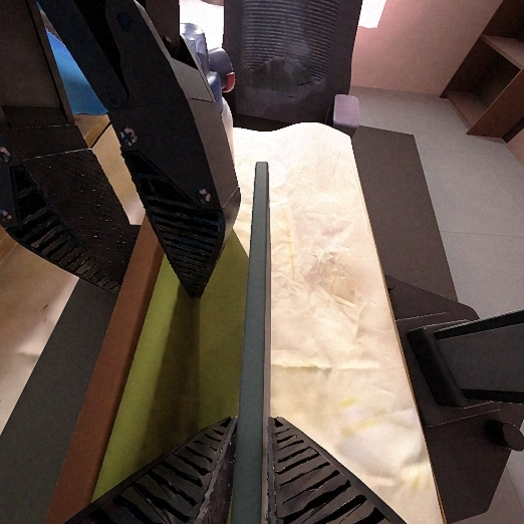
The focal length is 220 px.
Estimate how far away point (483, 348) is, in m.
0.445
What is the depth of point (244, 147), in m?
0.353
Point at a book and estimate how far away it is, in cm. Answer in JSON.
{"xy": [116, 371], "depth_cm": 7.7}
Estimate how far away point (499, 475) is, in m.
0.513
